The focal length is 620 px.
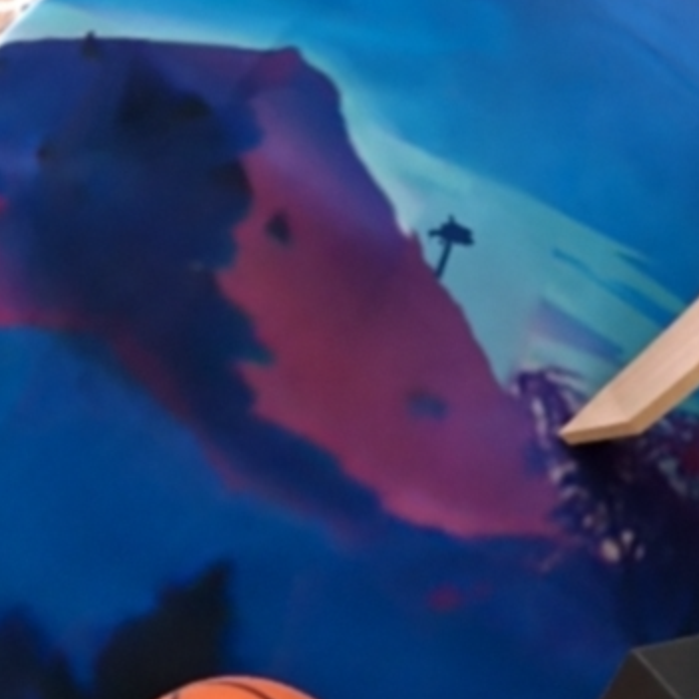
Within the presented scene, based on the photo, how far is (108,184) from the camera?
18.9 cm

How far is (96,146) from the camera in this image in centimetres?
19.4

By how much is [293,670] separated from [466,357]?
0.105 m

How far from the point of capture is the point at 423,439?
17.9 cm

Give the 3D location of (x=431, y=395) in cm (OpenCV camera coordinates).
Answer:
(2.4, 1.3, 18.4)

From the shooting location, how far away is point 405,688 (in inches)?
6.06

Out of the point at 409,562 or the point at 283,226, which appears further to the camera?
the point at 283,226

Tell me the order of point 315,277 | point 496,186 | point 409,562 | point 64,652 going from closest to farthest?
point 64,652
point 409,562
point 315,277
point 496,186

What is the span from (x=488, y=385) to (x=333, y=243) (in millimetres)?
65

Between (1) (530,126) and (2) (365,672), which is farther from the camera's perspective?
(1) (530,126)

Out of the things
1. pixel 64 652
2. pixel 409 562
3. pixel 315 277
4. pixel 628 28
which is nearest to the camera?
pixel 64 652

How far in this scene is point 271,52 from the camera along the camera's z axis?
8.73 inches

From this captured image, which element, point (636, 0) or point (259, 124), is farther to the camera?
point (636, 0)

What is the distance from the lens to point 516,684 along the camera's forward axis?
0.160 metres

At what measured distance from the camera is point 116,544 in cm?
15.2

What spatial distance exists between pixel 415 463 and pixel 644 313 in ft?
0.355

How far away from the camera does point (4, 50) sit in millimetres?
204

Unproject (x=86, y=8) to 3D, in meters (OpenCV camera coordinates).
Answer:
(-0.101, -0.147, 0.218)

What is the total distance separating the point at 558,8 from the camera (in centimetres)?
27.0

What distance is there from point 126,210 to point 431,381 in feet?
0.358

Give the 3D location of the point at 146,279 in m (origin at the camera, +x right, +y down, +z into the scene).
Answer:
(-0.060, -0.022, 0.180)

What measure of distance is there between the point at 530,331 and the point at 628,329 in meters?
0.042

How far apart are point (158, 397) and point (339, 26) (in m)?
0.169
